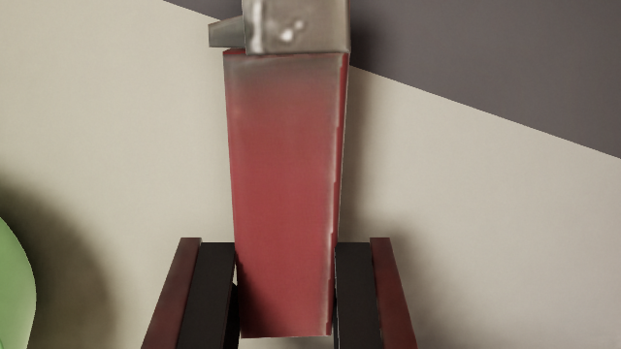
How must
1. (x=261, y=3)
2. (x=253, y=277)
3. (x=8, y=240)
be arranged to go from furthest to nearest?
(x=8, y=240) → (x=253, y=277) → (x=261, y=3)

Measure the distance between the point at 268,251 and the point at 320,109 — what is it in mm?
32

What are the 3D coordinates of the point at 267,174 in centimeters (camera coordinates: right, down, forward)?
(-0.8, 0.0, 9.6)

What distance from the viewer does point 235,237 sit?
0.102 meters

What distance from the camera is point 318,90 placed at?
0.090 m

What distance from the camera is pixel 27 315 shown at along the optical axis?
5.03 inches

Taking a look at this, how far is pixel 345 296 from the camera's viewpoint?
9.4 centimetres

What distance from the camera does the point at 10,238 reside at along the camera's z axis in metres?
0.130

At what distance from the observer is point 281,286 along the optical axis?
0.106 meters

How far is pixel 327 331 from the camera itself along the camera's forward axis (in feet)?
0.364

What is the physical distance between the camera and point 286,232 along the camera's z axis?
3.97 inches

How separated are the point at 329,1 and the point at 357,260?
51 mm

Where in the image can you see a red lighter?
(287, 271)

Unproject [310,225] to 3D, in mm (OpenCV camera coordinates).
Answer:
(0, 10, 100)

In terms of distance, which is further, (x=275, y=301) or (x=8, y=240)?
(x=8, y=240)

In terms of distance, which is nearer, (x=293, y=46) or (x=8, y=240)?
(x=293, y=46)

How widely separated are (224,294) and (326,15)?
55 mm

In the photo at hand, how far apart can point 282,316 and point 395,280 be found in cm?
2.8
